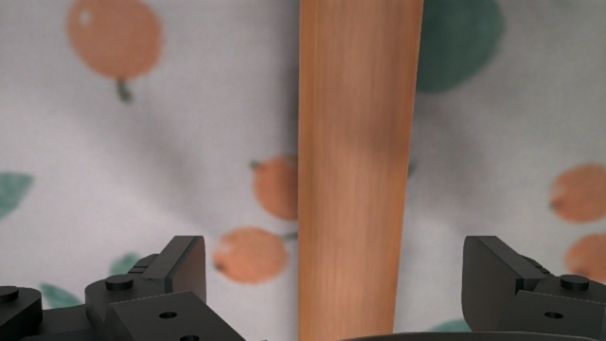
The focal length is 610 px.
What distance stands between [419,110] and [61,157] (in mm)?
97

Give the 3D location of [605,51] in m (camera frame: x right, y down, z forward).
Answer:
(0.075, -0.029, 0.152)

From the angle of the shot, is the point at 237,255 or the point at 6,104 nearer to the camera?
the point at 6,104

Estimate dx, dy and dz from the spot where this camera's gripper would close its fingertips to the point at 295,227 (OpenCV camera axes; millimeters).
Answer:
(-10, -10, 19)

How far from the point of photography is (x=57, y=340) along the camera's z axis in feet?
0.338

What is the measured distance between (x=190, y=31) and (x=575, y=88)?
98 millimetres

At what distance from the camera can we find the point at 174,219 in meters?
0.175

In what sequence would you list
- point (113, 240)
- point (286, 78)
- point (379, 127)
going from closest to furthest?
point (379, 127), point (286, 78), point (113, 240)

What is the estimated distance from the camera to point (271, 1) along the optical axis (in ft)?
0.480

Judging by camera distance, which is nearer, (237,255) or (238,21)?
(238,21)

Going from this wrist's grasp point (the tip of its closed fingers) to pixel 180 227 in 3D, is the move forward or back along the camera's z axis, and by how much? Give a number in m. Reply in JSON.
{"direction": "forward", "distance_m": 0.020}

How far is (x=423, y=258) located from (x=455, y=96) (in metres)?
0.051

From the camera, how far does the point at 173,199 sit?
0.564 feet

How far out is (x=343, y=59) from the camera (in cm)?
12.7

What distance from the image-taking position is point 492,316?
13.2 cm

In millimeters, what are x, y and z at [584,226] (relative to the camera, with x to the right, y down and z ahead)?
(81, 16, 176)

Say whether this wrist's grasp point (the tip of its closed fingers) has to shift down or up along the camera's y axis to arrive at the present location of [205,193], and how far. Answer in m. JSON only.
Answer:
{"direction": "up", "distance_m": 0.020}

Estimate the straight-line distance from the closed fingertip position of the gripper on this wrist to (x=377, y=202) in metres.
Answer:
0.025

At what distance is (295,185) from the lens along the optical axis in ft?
0.555

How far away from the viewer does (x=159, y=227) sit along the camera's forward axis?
6.93 inches

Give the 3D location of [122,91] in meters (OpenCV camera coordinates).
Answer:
(-0.046, -0.020, 0.157)

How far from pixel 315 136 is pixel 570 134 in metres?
0.072

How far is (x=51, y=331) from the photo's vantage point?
0.104m

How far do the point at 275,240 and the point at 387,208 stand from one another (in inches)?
1.72

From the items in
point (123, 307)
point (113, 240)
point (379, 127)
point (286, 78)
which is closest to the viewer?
point (123, 307)

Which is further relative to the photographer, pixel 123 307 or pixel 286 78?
pixel 286 78
